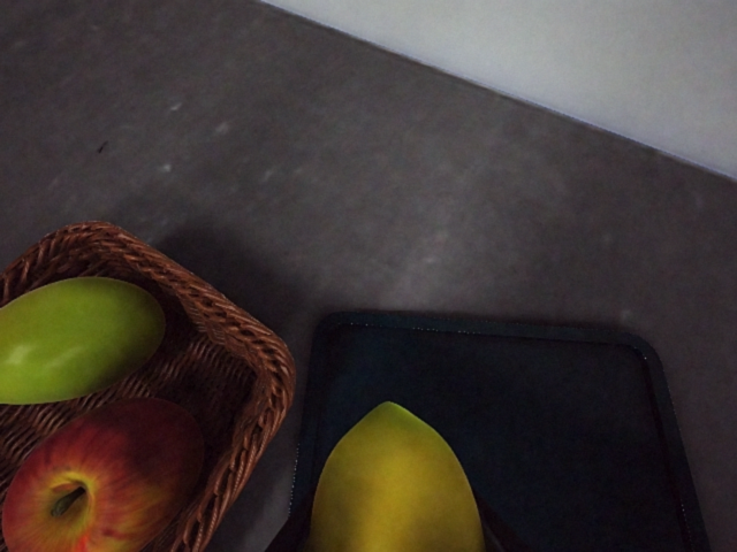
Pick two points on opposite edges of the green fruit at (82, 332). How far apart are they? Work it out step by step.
Physical span: about 6.9 cm
Edges: (82, 277), (82, 396)
Span in pixels = 396 - 277 = 119 px
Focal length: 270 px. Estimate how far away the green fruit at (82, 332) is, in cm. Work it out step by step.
Distance = focal length * physical span / span in pixels = 270 * 6.9 / 119 = 15.7 cm
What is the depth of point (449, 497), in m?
0.077
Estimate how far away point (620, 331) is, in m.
0.212
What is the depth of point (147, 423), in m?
0.138
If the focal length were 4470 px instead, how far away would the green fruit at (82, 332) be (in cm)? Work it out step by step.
Distance = focal length * physical span / span in pixels = 4470 * 6.9 / 119 = 259.2 cm
